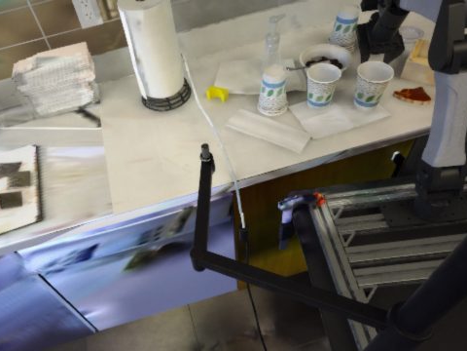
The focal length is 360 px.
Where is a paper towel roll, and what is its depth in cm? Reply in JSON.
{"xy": [157, 48], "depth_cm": 99.4}
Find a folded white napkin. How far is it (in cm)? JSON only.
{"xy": [288, 133], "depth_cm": 101.2}
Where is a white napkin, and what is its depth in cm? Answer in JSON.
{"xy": [338, 111], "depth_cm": 103.0}
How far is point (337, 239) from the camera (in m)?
0.86
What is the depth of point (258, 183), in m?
0.99
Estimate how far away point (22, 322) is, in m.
1.26
